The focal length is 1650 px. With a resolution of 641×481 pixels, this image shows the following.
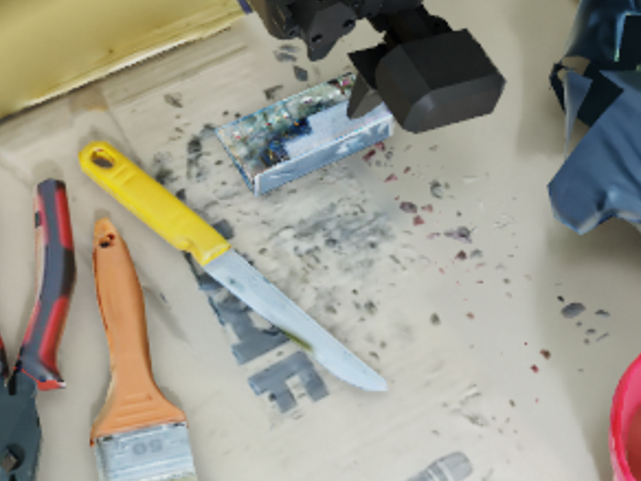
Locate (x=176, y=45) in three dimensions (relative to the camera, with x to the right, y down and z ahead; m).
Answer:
(-0.092, -0.125, 1.053)

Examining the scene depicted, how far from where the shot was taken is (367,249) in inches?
38.51

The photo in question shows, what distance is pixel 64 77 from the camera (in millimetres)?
1038

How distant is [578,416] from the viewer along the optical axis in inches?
36.51

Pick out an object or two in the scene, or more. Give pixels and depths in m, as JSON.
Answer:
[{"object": "circuit board", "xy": [323, 124], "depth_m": 0.994}, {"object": "orange handled paintbrush", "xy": [135, 442], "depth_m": 0.897}, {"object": "yellow handled knife", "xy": [220, 262], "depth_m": 0.963}]

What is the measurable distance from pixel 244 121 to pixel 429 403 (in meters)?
0.216

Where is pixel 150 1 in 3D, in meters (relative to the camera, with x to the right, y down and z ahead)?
(-0.111, -0.156, 1.071)

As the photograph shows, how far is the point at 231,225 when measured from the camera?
985 mm

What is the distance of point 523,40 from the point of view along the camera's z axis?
1.062 m

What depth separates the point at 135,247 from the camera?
975 millimetres

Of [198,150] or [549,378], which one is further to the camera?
[198,150]

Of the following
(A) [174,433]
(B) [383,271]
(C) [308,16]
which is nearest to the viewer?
(C) [308,16]

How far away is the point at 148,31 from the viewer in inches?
41.66

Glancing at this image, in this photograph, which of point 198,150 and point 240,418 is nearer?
point 240,418

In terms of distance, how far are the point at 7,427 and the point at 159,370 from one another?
0.299 feet

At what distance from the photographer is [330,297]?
3.155 ft

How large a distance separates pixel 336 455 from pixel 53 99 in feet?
0.967
